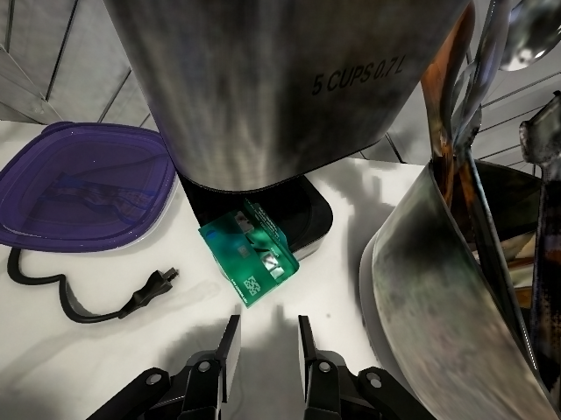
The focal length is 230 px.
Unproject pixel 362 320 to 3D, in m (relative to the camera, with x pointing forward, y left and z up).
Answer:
(0.241, -0.088, -0.119)

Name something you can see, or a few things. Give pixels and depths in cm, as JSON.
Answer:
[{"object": "lidded container", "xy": [150, 230], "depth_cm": 23.4}, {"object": "purple lid", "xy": [74, 171], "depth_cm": 25.3}, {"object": "grey serving spoon", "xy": [500, 12], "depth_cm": 10.9}, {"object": "black plug cord", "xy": [157, 279], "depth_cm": 22.9}]

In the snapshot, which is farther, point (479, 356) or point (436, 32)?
point (479, 356)

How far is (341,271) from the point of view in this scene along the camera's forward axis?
269 mm

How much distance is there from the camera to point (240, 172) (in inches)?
3.77

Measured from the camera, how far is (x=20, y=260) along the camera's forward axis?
24.6cm

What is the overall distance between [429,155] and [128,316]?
1.511 ft

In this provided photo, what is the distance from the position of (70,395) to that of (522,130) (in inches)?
17.58

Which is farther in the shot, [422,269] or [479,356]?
[422,269]

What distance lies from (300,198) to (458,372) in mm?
192

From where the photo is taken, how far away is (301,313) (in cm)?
24.0

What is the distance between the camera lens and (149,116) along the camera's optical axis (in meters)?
0.339

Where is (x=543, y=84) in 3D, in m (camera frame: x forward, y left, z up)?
(0.267, -0.312, 0.149)

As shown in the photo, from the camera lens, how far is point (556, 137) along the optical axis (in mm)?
167

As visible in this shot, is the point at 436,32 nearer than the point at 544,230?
Yes

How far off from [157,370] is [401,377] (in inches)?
7.57

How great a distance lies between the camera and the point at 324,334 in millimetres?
231

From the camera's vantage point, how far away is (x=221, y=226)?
0.746 feet
